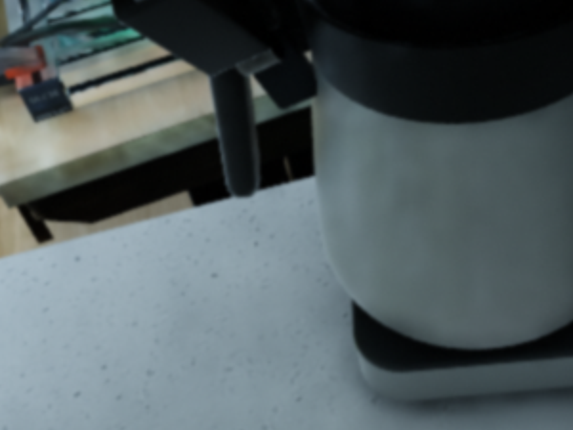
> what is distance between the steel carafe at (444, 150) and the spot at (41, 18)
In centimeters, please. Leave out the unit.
62.0
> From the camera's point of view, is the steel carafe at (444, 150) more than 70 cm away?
no
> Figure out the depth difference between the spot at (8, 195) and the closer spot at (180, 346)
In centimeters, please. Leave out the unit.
32.1
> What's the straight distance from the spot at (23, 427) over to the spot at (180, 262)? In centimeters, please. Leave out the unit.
12.6
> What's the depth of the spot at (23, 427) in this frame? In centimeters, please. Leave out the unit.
49.1
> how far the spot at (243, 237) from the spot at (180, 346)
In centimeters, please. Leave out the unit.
8.1
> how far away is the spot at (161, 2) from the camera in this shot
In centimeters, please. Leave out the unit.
28.7
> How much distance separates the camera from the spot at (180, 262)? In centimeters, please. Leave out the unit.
54.7
